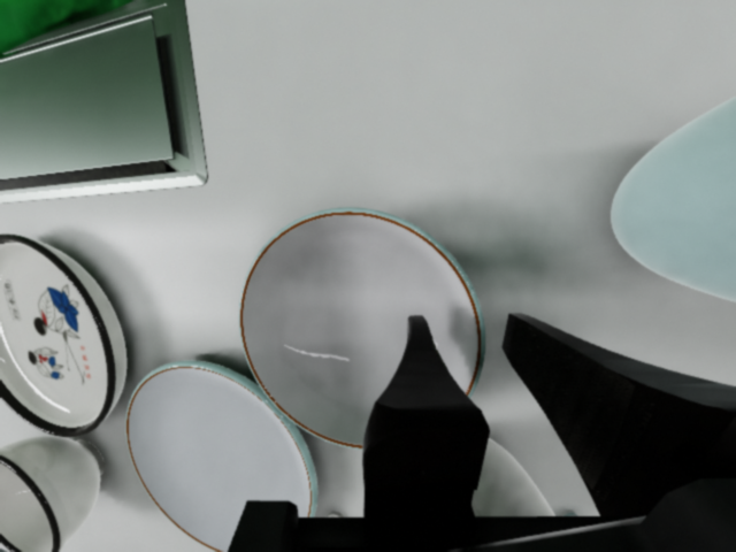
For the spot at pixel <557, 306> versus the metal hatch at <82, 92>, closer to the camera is the spot at pixel <557, 306>.
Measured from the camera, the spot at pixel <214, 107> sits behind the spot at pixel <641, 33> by 0.053 m.
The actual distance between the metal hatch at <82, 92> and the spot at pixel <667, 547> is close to 0.337 m.
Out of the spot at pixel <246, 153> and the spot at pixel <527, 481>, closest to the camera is the spot at pixel <527, 481>.
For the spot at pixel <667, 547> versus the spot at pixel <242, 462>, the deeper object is the spot at pixel <242, 462>.
